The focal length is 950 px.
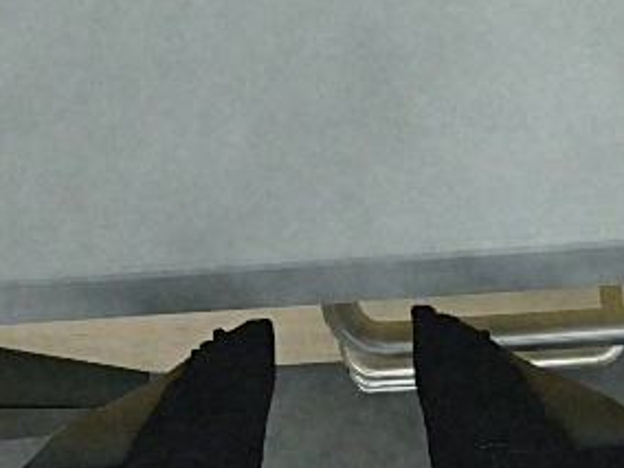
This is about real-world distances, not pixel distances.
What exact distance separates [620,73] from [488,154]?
14 mm

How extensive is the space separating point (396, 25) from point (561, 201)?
2.2 centimetres

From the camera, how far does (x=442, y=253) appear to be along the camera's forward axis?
0.085 m

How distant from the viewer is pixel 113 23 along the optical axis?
9.0 centimetres

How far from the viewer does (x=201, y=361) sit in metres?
0.143

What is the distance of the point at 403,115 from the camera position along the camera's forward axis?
8.7 centimetres

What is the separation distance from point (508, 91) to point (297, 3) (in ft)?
0.069

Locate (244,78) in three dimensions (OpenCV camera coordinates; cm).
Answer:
(-0.6, -1.4, 8.8)

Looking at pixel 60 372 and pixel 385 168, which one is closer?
pixel 385 168

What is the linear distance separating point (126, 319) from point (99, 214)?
11.61 inches

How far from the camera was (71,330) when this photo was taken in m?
0.405

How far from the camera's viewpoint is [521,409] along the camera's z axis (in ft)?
0.354

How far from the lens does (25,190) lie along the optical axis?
0.288ft

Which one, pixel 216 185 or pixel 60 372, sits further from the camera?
pixel 60 372

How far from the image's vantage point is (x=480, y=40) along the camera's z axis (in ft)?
0.288

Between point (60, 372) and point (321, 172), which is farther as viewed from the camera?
point (60, 372)

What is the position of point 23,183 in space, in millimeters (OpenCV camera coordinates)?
(-27, -5, 88)
